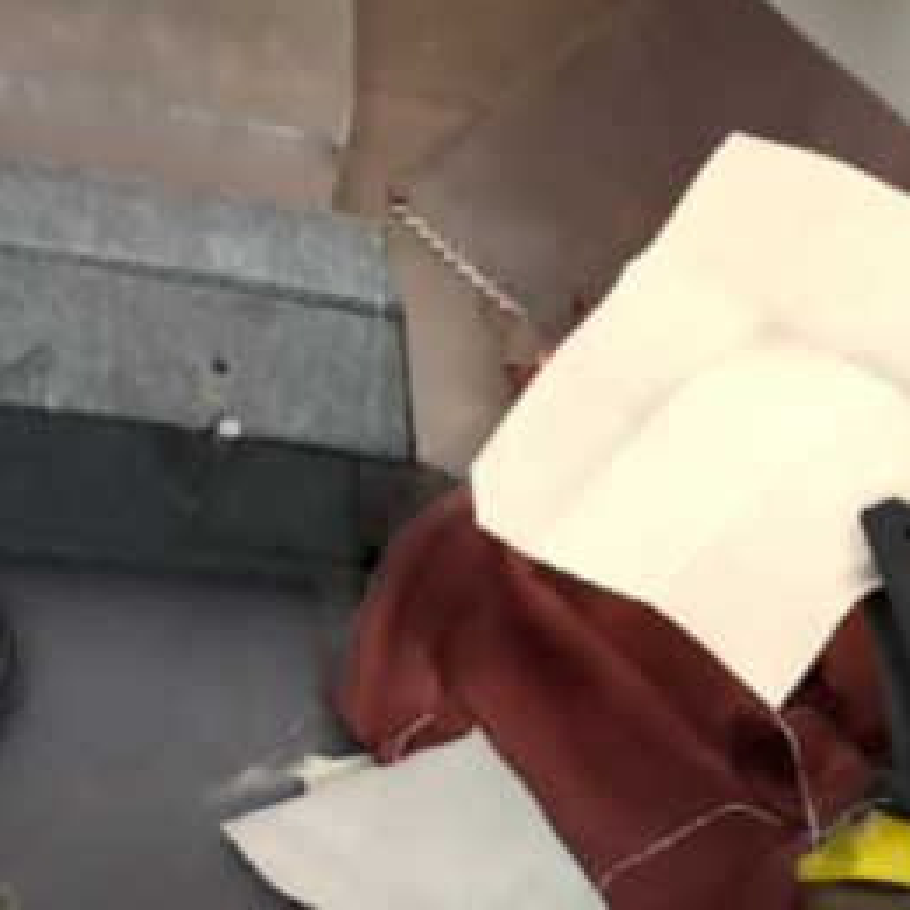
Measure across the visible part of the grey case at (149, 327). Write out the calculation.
Actual size ≈ 14.0 cm
Edges: (126, 559), (164, 179)
Size in the image = √((164 - 126)² + (559 - 179)²) = 382 px
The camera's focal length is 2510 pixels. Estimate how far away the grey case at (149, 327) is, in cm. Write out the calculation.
Depth = focal length · actual size / size in the image = 2510 · 14.0 / 382 = 92.0 cm
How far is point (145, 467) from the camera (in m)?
0.897
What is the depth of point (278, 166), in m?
0.984
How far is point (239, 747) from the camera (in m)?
0.854
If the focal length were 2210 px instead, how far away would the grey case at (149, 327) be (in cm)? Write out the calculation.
Depth = focal length · actual size / size in the image = 2210 · 14.0 / 382 = 81.0 cm
